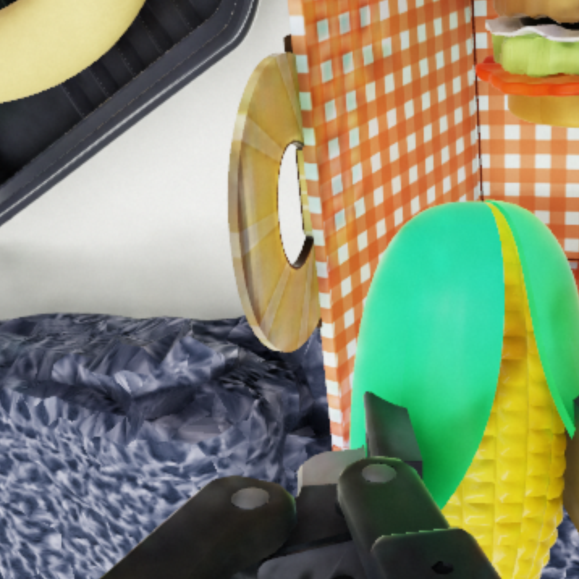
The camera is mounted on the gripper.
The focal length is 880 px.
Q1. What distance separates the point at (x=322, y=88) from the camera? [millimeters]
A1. 233

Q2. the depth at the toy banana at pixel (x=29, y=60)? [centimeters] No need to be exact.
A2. 34

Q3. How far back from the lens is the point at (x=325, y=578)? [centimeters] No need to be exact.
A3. 12

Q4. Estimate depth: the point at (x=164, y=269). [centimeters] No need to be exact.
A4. 41

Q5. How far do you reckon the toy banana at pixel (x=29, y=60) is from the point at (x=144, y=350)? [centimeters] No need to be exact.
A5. 12

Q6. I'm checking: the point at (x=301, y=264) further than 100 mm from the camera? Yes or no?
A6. Yes.

